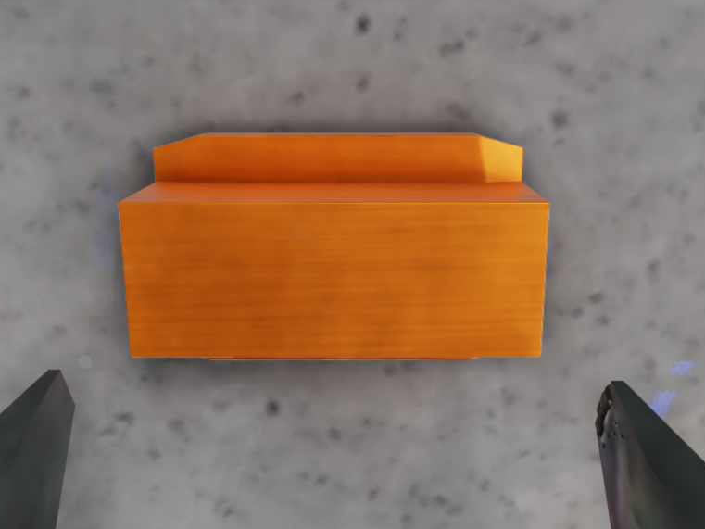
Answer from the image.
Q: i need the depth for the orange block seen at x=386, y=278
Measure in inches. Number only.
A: 4.3
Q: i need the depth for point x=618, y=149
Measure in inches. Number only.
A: 5.1
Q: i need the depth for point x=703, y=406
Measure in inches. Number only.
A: 5.5
